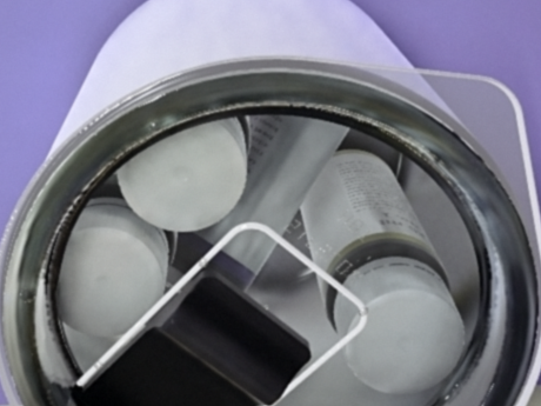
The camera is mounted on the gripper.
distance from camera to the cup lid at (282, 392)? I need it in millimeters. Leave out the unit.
159
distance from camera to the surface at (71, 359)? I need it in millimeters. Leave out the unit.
161
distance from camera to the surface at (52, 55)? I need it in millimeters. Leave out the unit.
234
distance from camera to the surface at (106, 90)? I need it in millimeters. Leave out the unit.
154
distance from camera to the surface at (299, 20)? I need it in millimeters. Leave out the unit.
167
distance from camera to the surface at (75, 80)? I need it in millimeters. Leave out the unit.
236
